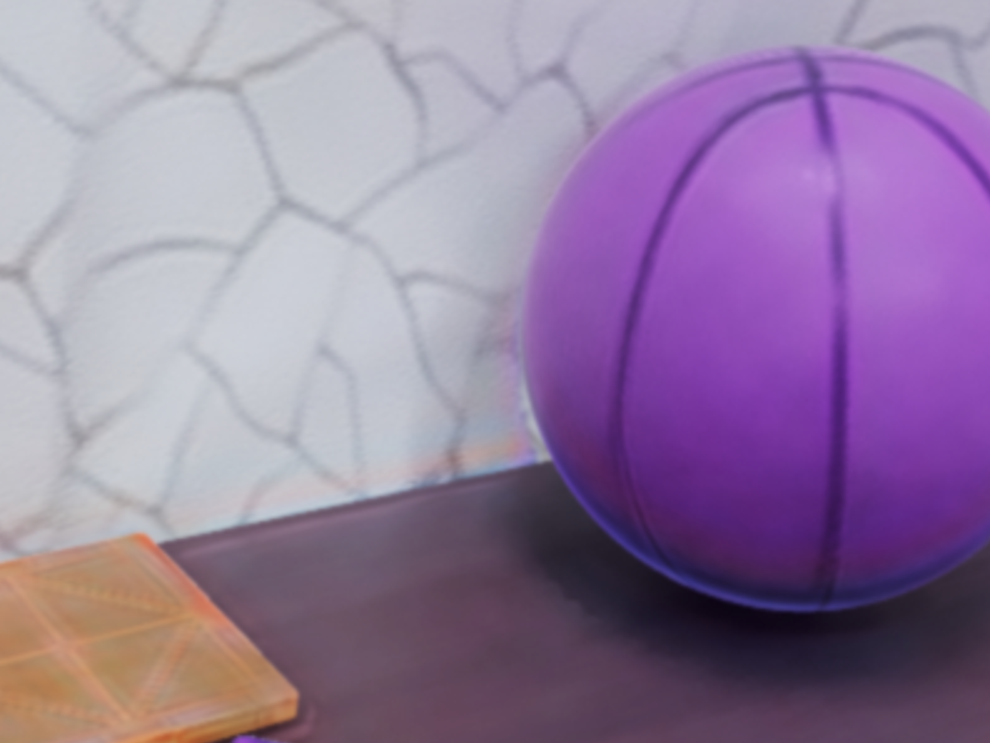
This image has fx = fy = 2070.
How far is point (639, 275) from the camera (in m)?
0.448
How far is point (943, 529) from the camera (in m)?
0.465
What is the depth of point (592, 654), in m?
0.492
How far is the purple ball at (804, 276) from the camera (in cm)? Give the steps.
Real size: about 12.8 cm
Edges: (804, 45), (804, 610)
Apparent size = 610 - 45 = 565 px
Depth = focal length * real size / apparent size = 2070 * 12.8 / 565 = 46.9 cm
